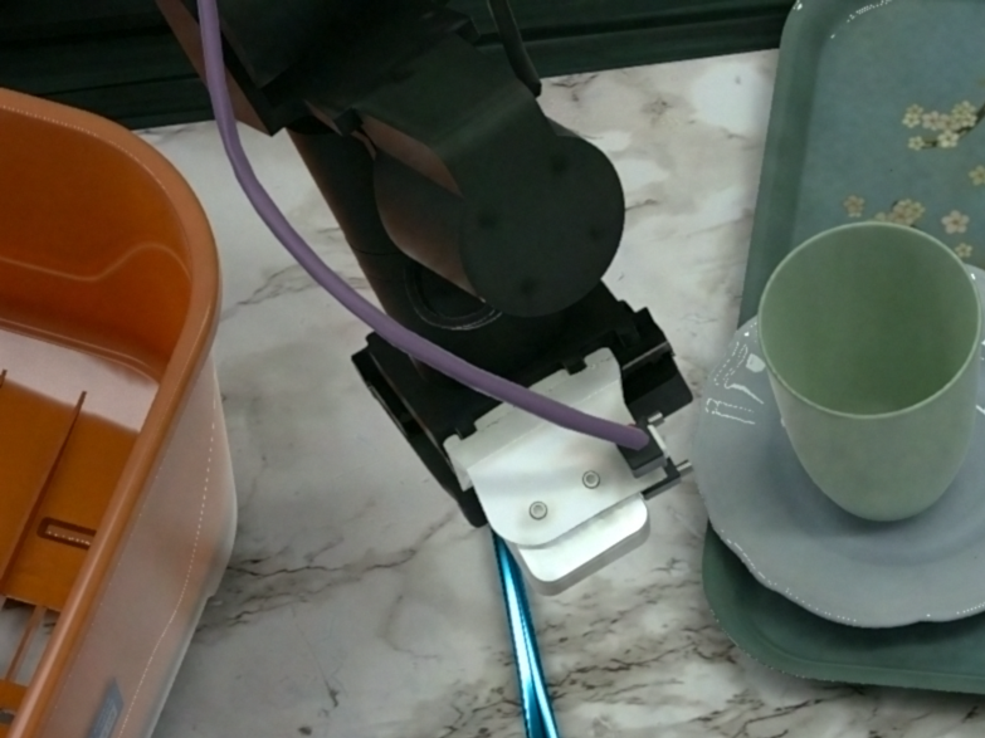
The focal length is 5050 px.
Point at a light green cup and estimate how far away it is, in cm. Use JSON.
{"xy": [830, 347], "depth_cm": 180.4}
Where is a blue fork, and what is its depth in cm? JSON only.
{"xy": [539, 723], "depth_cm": 180.2}
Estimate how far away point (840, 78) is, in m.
1.915
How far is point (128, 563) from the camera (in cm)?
170.4
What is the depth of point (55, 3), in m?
1.936
